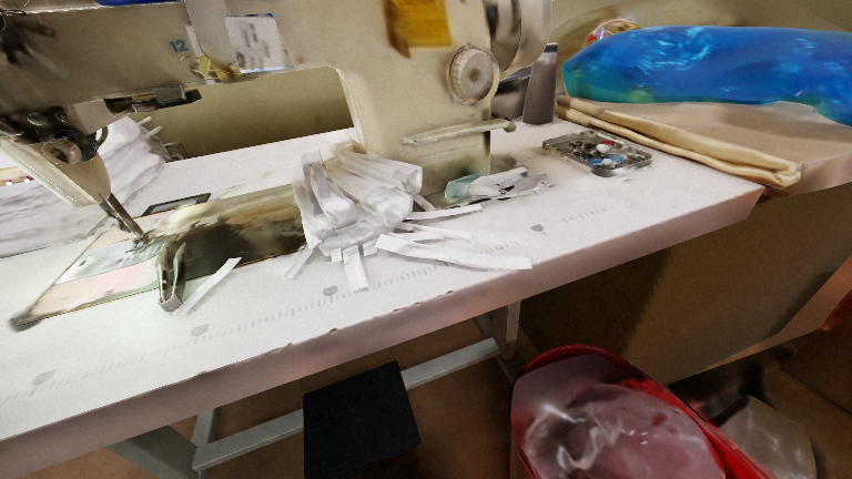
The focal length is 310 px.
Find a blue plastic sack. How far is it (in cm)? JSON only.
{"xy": [680, 77], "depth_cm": 50.9}
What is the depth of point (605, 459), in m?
0.437
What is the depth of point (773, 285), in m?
0.715
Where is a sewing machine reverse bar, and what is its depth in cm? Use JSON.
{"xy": [482, 125], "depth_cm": 32.2}
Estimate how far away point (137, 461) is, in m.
0.659
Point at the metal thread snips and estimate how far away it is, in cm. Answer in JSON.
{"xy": [179, 289], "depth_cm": 26.5}
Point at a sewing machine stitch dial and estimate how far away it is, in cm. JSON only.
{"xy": [464, 73], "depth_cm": 28.7}
